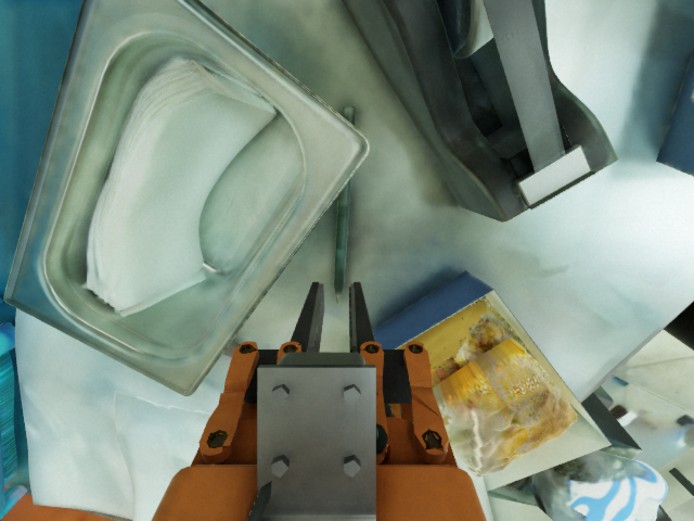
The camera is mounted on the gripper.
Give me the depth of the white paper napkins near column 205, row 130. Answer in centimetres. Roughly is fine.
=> 16 centimetres
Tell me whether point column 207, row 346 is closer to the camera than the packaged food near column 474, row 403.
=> yes
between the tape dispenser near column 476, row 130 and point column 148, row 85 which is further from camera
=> the tape dispenser near column 476, row 130
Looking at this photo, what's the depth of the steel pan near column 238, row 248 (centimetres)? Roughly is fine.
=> 23 centimetres
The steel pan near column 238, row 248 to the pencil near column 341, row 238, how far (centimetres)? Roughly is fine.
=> 8 centimetres
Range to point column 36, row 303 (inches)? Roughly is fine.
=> 6 inches
